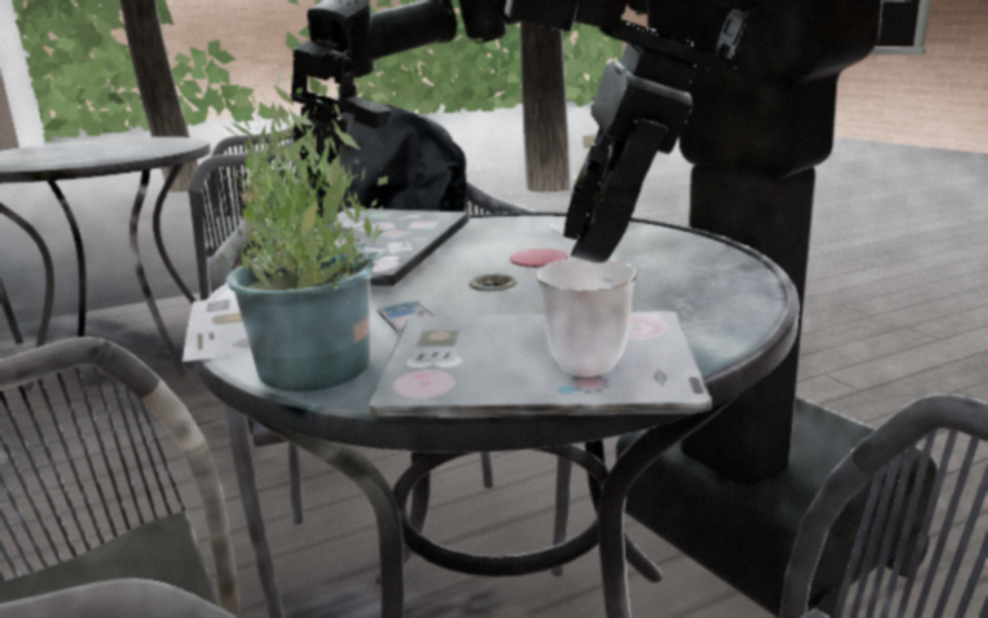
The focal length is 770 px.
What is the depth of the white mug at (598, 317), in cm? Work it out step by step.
Real size ~ 7.8 cm
Edge pixels: (543, 315), (629, 319)
Size in the image = sqrt((629 - 543)**2 + (319 - 315)**2) = 86 px
Distance from the camera = focal length * real size / size in the image = 770 * 7.8 / 86 = 69.8 cm
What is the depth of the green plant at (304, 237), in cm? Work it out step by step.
Real size ~ 28.4 cm
Edge pixels: (301, 390), (307, 111)
Size in the image = sqrt((307 - 301)**2 + (390 - 111)**2) = 279 px
Distance from the camera = focal length * real size / size in the image = 770 * 28.4 / 279 = 78.4 cm
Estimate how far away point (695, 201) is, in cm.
134.8
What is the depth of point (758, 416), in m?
1.368
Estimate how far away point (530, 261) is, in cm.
113.5
